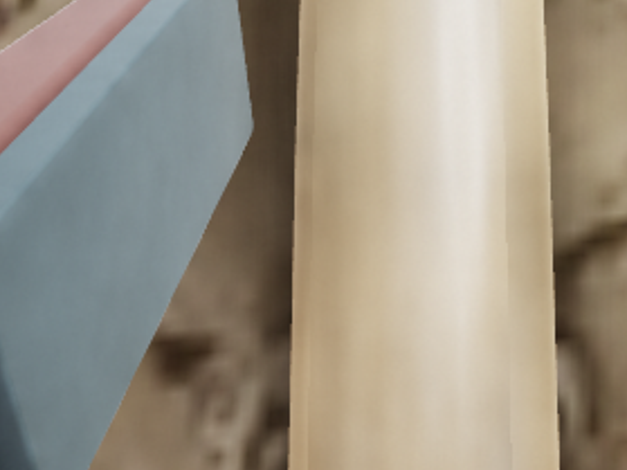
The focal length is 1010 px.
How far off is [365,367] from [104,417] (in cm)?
3.5

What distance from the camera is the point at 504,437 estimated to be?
0.314 ft

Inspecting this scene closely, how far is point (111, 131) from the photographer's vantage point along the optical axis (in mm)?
70

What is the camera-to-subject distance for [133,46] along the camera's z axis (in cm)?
7.8

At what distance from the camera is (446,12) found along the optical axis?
102 mm

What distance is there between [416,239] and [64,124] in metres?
0.04

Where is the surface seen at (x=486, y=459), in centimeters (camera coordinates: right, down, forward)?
(1.7, 2.2, 9.5)

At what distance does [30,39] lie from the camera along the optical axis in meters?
0.08

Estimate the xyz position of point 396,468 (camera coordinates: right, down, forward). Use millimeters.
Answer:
(8, 22, 95)

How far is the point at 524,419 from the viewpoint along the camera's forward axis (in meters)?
0.10

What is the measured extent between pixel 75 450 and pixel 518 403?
0.05 meters

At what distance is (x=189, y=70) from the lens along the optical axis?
0.09m

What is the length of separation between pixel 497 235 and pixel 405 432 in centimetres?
2.1

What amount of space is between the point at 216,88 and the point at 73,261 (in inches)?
1.45

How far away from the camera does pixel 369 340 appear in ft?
0.32

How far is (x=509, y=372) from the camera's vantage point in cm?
9.7

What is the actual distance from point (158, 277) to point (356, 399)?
27 millimetres

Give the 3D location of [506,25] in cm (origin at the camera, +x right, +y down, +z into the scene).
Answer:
(2.0, -2.2, 10.3)
